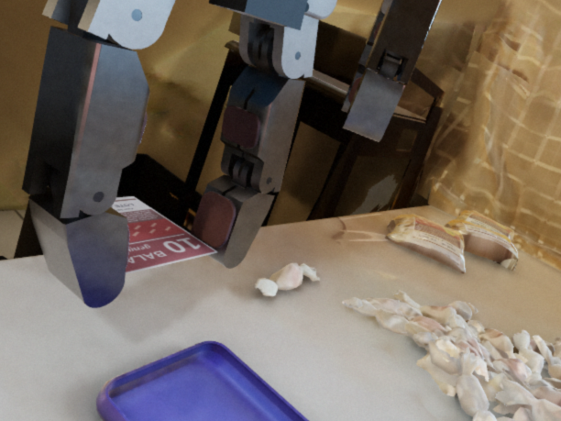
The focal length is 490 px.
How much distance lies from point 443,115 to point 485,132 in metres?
0.154

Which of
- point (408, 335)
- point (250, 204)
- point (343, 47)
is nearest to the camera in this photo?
point (250, 204)

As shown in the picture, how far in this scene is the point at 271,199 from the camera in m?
0.327

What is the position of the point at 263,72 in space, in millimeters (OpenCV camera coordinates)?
(-10, -86, 299)

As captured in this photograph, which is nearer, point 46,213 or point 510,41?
point 46,213

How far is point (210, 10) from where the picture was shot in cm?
129.5

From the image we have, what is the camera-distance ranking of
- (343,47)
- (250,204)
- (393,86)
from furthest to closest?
(343,47)
(393,86)
(250,204)

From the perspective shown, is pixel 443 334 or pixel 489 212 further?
pixel 489 212

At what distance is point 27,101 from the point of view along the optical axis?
1.956 m

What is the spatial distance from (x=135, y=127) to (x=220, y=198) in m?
0.095

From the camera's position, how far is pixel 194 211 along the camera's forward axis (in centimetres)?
133.6

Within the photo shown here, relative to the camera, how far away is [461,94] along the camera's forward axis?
808 millimetres

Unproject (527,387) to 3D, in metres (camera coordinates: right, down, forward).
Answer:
(0.182, 0.130, 0.352)

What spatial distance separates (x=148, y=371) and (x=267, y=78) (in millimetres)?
175

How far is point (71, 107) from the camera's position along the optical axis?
0.691ft

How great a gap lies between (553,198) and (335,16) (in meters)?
0.602

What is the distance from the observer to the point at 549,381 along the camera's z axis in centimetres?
38.4

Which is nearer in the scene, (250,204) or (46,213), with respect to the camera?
(46,213)

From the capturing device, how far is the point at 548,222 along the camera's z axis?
76.2cm

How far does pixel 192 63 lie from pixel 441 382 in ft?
3.881

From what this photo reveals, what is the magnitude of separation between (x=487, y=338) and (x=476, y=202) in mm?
430

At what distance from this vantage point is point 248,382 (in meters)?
0.295

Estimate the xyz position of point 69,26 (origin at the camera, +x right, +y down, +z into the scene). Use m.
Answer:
(-0.087, -0.078, 0.211)
